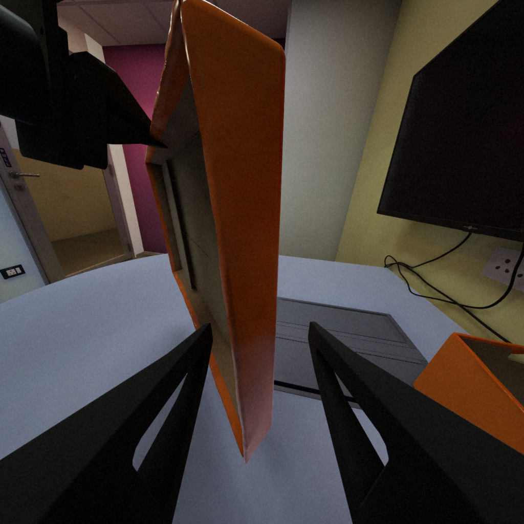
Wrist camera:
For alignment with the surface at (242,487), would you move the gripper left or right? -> left
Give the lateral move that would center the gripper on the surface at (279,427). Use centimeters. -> 2.9 centimeters to the right
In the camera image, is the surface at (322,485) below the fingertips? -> yes
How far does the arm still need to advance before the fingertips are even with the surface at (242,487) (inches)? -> 0.3 inches
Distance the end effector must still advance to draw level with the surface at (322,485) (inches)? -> 0.4 inches
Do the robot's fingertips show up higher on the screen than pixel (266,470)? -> yes
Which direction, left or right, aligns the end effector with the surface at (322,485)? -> right
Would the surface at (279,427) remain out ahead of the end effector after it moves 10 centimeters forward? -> no
